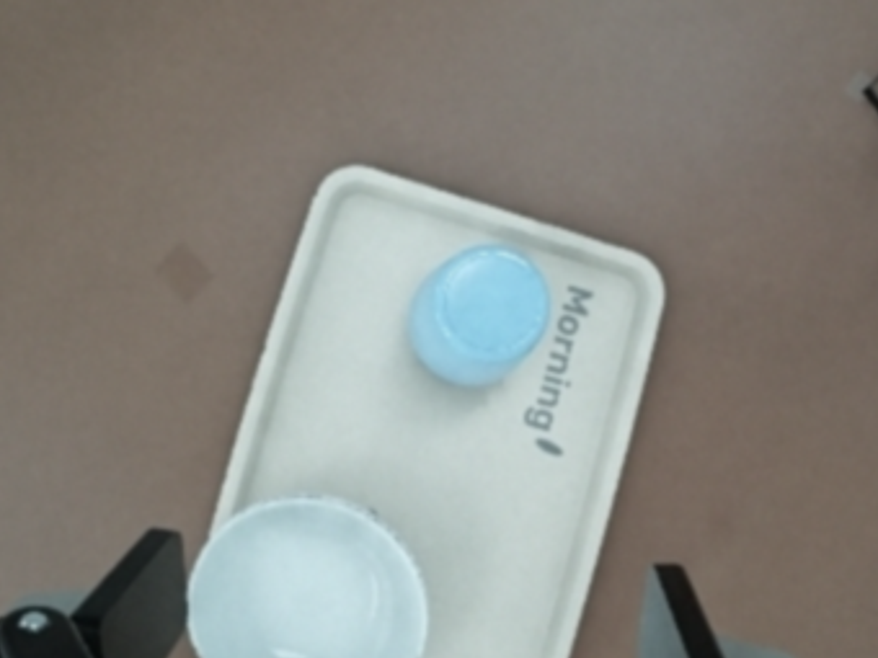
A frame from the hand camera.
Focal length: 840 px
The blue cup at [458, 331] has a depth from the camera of 39.6 centimeters.
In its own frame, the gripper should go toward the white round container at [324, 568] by 7.9 centimeters to the left and 13.7 centimeters down.
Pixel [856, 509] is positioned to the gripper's right.
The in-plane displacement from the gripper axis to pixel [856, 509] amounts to 24.8 centimeters to the right and 14.4 centimeters down.
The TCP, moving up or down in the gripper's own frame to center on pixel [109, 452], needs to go 8.2 centimeters down.
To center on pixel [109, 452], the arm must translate left.
